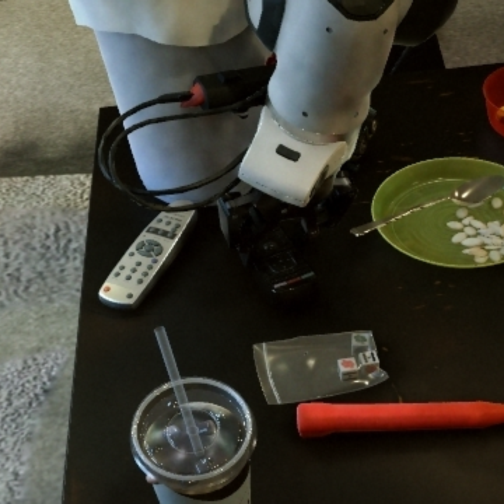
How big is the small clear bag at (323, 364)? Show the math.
Real size ≈ 11.0 cm
Edges: (259, 376), (376, 355)
Size in pixels = √((376 − 259)² + (376 − 355)²) = 119 px
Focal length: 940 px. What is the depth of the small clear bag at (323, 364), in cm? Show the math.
Distance = focal length × real size / size in pixels = 940 × 11.0 / 119 = 86.9 cm
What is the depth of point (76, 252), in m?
1.68
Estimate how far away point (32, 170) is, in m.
1.89
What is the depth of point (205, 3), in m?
0.89
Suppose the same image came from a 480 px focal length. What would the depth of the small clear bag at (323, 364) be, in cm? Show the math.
Distance = focal length × real size / size in pixels = 480 × 11.0 / 119 = 44.4 cm
